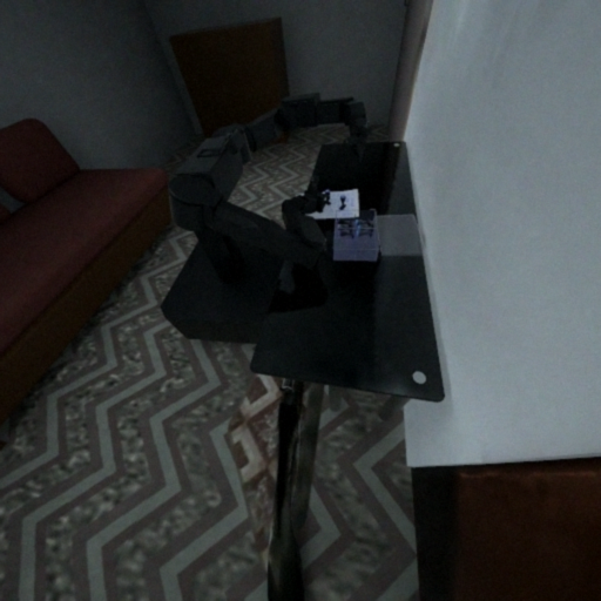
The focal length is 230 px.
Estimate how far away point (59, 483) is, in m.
0.945
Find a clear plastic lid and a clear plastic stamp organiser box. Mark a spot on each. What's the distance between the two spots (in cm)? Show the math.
Clear plastic lid: at (394, 235), depth: about 89.9 cm
Clear plastic stamp organiser box: at (363, 242), depth: about 90.1 cm
Difference across the image: about 12.4 cm
Depth difference = 90.1 - 89.9 = 0.2 cm
Straight-line distance = sqrt(difference across the image^2 + depth difference^2) = sqrt(12.4^2 + 0.2^2) = 12.4 cm
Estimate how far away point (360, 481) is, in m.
0.850
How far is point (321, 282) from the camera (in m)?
0.808
